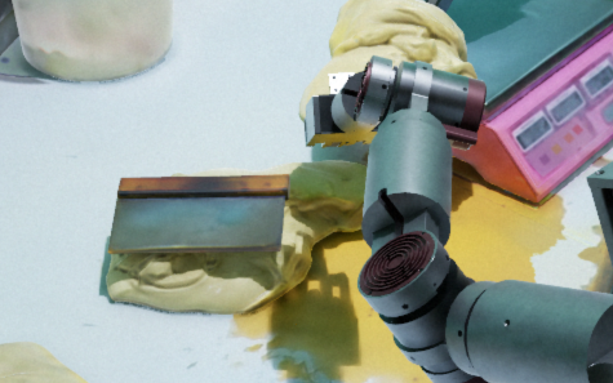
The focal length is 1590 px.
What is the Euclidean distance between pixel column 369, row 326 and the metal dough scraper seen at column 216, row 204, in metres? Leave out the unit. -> 0.23
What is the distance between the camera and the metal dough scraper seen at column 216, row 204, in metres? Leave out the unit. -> 1.83
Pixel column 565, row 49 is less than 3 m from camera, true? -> Yes.
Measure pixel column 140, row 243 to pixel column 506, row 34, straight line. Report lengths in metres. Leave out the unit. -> 0.59
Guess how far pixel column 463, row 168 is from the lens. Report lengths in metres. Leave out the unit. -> 2.03
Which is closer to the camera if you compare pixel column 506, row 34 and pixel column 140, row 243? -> pixel column 140, row 243
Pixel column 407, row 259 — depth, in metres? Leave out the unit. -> 1.24
